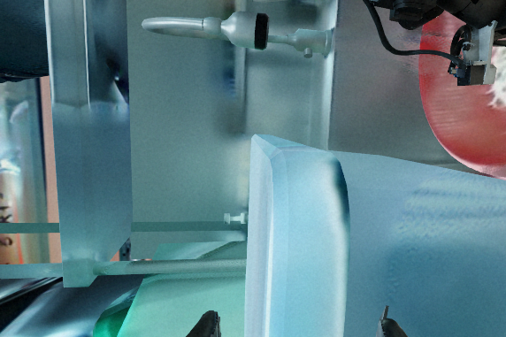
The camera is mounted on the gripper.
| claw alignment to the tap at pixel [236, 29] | 9 cm to the left; 4 cm up. |
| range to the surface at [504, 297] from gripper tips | 9 cm. |
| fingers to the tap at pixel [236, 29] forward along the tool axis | 38 cm. |
